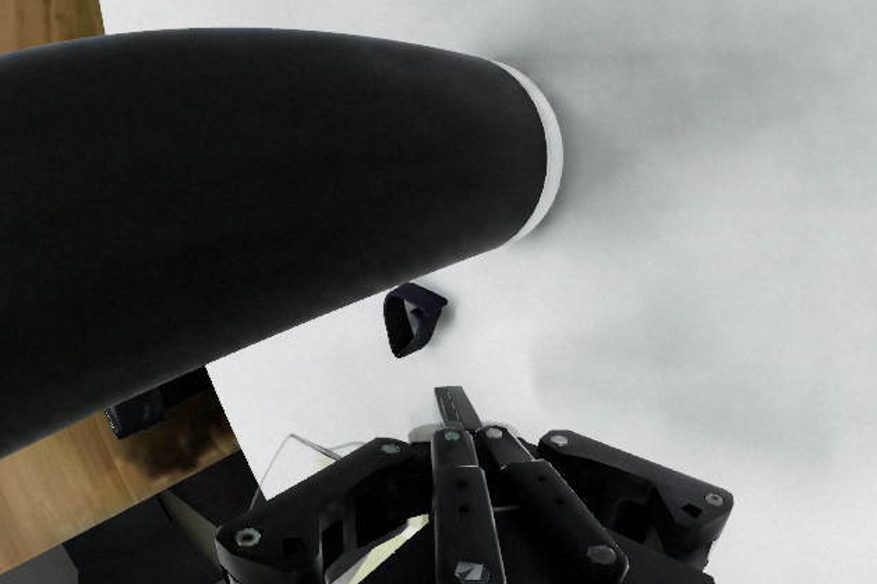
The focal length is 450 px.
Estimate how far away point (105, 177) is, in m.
0.047
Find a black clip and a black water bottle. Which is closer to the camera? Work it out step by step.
Black clip: pixel (423, 297), depth ≈ 19.2 cm
Black water bottle: pixel (53, 167), depth ≈ 4.2 cm
Compare the depths: 4.2 < 19.2
Closer to the camera: black water bottle
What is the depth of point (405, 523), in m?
0.121
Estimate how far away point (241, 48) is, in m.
0.062
